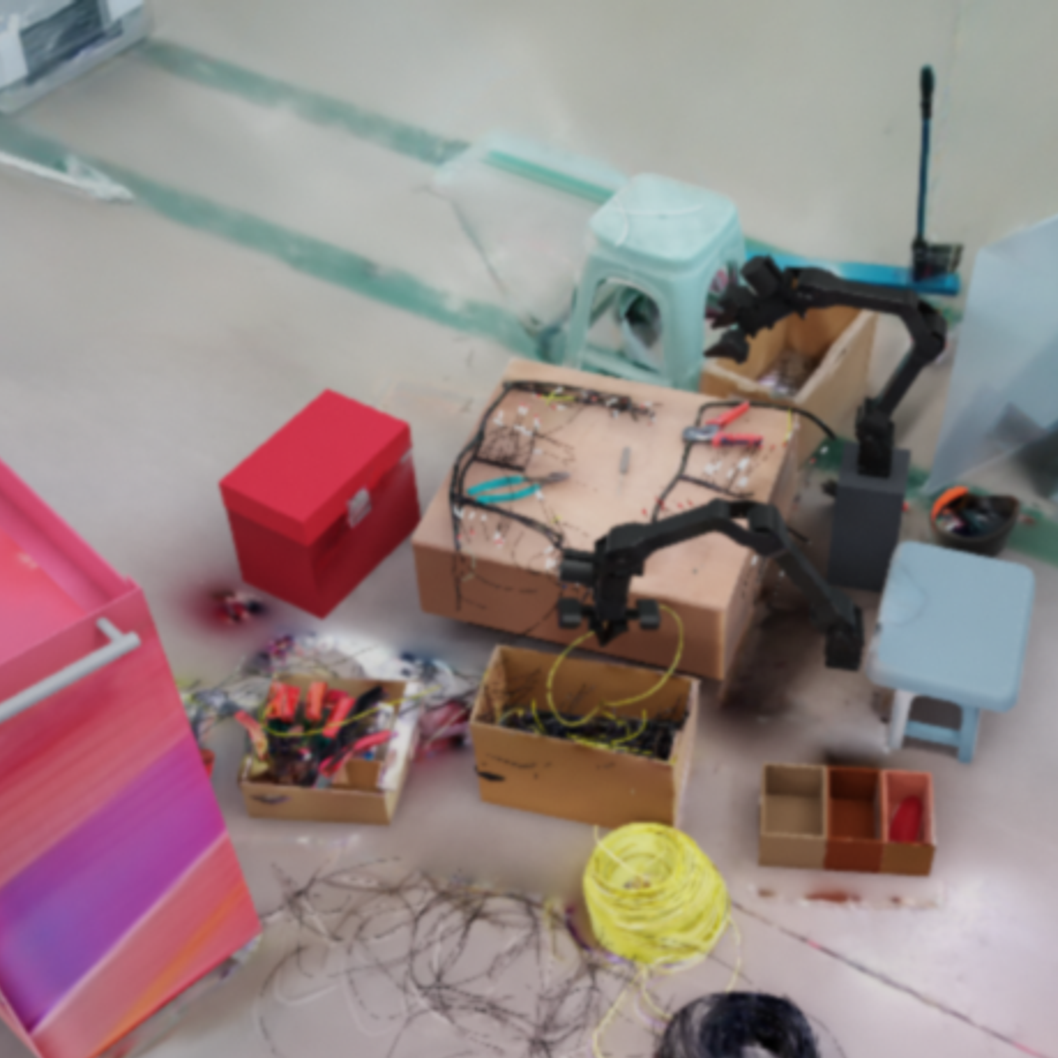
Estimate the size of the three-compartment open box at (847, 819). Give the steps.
Actual span ~ 33.4 cm
Endpoints: (758, 814), (933, 824)
Apparent span = sqrt((933 - 758)**2 + (824 - 814)**2) = 175 px
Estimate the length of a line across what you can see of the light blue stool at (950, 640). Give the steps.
Actual span ~ 40.4 cm
Endpoints: (929, 739), (969, 553)
Apparent span = sqrt((969 - 929)**2 + (739 - 553)**2) = 190 px
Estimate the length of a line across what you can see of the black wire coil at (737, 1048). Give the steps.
Actual span ~ 26.5 cm
Endpoints: (659, 1048), (815, 1048)
Apparent span = 815 - 659 = 156 px
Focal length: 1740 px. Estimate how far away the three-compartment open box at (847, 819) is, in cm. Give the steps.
Depth = focal length * actual span / apparent span = 1740 * 33.4 / 175 = 332.1 cm
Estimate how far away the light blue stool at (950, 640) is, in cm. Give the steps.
Depth = focal length * actual span / apparent span = 1740 * 40.4 / 190 = 370.0 cm
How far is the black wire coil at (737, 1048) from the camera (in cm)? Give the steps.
Depth = focal length * actual span / apparent span = 1740 * 26.5 / 156 = 295.6 cm
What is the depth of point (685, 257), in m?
3.86
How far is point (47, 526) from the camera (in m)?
2.58
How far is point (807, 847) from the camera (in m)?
3.21
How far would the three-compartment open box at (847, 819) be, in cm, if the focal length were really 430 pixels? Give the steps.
Depth = focal length * actual span / apparent span = 430 * 33.4 / 175 = 82.1 cm
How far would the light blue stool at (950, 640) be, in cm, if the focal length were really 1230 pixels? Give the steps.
Depth = focal length * actual span / apparent span = 1230 * 40.4 / 190 = 261.5 cm
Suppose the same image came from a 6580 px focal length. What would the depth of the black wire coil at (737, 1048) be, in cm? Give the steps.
Depth = focal length * actual span / apparent span = 6580 * 26.5 / 156 = 1117.8 cm
